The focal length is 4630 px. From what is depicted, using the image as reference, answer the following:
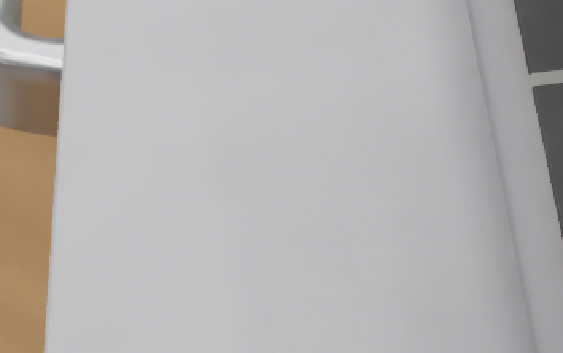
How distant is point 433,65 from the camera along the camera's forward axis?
18.94 inches

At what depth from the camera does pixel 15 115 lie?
598 mm

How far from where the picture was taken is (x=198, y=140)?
0.476 m

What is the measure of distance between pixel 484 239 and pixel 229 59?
0.036m

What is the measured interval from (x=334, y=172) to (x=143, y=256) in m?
0.022

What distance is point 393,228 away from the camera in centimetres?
46.7

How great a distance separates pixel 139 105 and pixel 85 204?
0.047ft

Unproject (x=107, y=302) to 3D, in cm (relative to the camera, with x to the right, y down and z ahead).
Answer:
(-1.7, 1.3, 46.2)

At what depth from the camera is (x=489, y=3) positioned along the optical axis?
1.502 ft

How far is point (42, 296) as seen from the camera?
1.438m

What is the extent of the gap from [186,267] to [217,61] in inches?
1.10

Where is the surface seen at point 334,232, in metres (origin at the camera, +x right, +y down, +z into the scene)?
(0.005, 0.006, 0.467)

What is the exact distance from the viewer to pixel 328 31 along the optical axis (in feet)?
1.591

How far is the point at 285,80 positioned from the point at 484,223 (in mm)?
28

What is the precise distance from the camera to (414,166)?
18.59 inches

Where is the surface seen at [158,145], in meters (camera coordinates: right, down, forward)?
(-0.013, -0.003, 0.476)

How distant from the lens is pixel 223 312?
46.1cm
